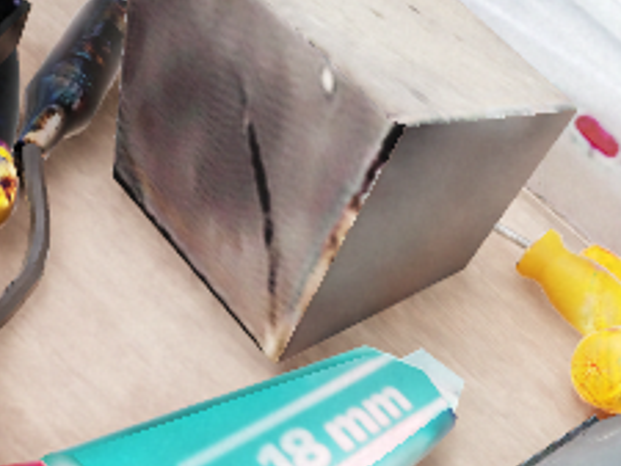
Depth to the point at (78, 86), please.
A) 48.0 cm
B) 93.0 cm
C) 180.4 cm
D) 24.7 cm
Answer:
D
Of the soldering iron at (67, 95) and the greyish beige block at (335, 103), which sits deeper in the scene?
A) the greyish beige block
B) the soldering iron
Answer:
B
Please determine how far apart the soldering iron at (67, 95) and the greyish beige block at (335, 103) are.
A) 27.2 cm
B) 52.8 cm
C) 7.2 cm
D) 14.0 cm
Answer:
C
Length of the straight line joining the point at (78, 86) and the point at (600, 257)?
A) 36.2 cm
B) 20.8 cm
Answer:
B
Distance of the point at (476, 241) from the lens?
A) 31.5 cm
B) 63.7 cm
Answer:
A
